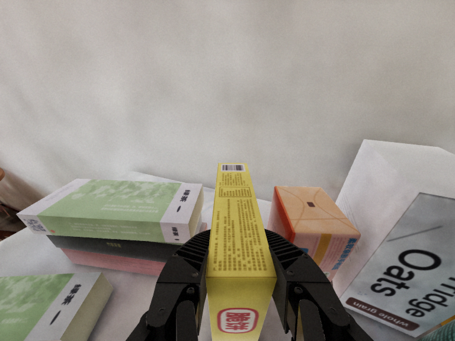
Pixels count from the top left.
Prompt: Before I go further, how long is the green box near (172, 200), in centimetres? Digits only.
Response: 19.2

